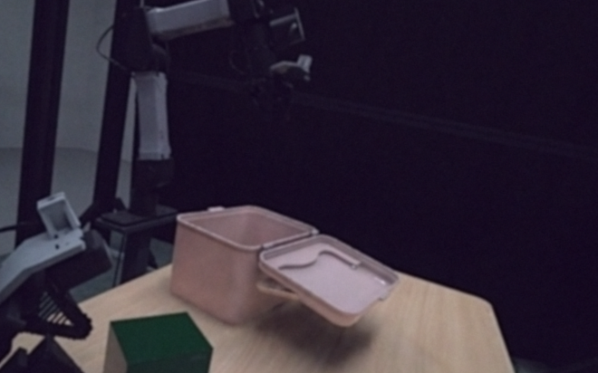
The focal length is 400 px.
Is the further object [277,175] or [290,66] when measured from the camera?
[277,175]

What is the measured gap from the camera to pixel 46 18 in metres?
0.687

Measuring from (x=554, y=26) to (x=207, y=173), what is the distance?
5.793 ft

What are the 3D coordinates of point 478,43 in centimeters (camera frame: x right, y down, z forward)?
(74.7, -59.7, 171.3)

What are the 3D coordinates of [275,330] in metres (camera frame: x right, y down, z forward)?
(-0.037, 0.216, 0.587)

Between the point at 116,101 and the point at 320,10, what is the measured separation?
1098mm

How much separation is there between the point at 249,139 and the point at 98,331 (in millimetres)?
1721

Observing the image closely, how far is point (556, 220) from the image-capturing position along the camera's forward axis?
5.681ft

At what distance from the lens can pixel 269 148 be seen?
2095mm

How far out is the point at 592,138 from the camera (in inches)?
64.44

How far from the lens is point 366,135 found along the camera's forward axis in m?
1.894

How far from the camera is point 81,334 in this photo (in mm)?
372

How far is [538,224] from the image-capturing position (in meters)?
1.755

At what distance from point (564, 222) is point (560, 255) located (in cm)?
14.8

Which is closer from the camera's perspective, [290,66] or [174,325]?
[174,325]

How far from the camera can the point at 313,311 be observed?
67.6 centimetres

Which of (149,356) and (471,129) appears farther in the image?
(471,129)
